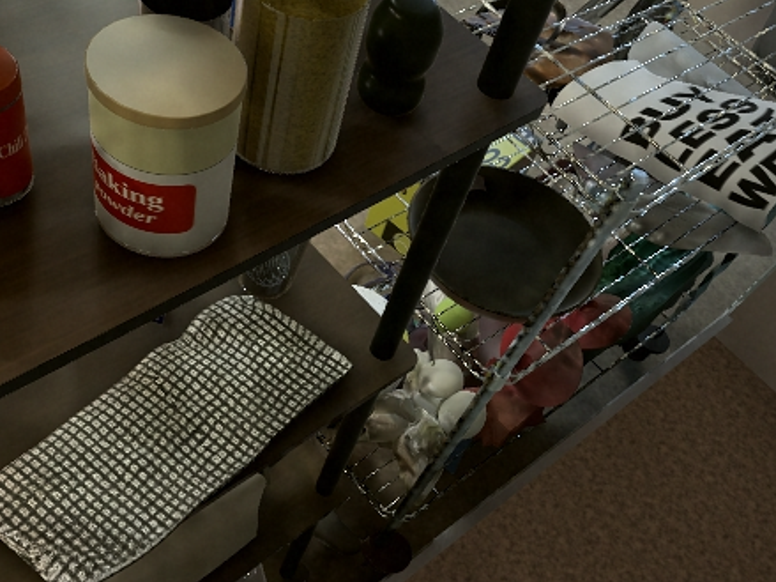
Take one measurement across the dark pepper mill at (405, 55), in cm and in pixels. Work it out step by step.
Physical span ≈ 4.6 cm
Opposite edges: (366, 47), (434, 62)
Span in the image = √((434 - 366)² + (62 - 47)²) = 70 px
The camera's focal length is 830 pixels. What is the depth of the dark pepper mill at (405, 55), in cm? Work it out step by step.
Distance from the camera = focal length × physical span / span in the image = 830 × 4.6 / 70 = 54.5 cm
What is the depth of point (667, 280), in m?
1.43
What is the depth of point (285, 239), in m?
0.50
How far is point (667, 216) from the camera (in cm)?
119.7
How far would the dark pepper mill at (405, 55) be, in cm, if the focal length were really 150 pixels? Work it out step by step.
Distance from the camera = focal length × physical span / span in the image = 150 × 4.6 / 70 = 9.9 cm
